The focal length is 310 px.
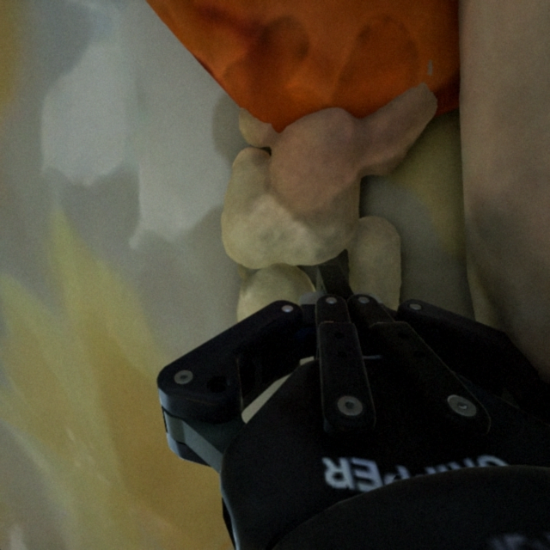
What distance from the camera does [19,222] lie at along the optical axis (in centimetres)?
31.9

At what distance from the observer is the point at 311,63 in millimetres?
143

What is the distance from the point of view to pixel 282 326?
11.1 cm

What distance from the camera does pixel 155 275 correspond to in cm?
25.6

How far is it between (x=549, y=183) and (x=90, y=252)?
314 mm

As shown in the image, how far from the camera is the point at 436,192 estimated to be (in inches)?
6.61

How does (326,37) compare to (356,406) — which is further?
(326,37)

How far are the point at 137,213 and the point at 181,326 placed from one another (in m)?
0.099

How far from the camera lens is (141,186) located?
0.250 meters

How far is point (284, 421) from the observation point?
75mm

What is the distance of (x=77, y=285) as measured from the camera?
0.297 meters

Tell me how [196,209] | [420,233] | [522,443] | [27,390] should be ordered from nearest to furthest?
1. [522,443]
2. [420,233]
3. [196,209]
4. [27,390]

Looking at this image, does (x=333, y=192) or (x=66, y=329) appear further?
(x=66, y=329)

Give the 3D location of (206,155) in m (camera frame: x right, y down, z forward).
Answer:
(-0.048, -0.084, 0.220)

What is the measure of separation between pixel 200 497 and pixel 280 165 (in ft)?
0.886

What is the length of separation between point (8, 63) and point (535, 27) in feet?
1.329

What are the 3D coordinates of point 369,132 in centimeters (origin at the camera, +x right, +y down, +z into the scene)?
(4.6, -6.9, 15.2)
